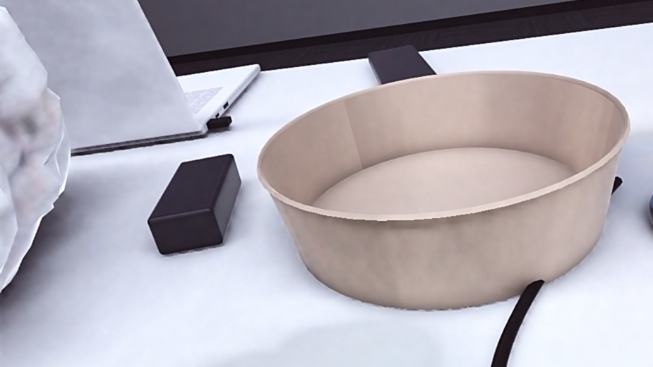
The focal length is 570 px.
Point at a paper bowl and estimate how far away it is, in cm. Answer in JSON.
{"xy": [480, 224], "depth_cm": 21.5}
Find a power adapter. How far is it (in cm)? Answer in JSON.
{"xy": [207, 188], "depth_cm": 34.0}
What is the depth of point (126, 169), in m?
0.471
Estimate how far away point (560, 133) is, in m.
0.332
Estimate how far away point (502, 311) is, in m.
0.235
